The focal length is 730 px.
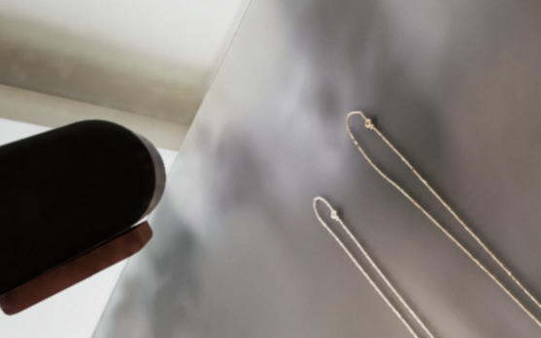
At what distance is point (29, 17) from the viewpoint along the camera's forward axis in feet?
1.771

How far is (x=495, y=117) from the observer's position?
354mm

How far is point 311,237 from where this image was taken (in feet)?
1.489

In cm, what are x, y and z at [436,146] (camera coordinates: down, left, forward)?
(-1.2, -8.8, 38.2)

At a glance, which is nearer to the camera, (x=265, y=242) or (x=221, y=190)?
(x=265, y=242)

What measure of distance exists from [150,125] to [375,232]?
0.914 feet

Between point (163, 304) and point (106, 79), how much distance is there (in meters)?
0.186

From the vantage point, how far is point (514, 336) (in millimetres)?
327

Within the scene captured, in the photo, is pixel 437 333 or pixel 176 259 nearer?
pixel 437 333

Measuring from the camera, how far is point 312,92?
47.5cm

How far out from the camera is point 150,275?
61.4 cm

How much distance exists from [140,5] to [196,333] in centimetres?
25.1

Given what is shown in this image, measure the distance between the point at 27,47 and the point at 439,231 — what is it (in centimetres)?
34.4

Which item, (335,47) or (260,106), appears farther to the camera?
(260,106)

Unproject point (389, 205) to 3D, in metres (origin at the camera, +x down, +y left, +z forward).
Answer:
(0.020, -0.066, 0.404)

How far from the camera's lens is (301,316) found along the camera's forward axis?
0.450 metres

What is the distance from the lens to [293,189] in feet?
1.560

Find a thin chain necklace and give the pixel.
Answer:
(334, 217)
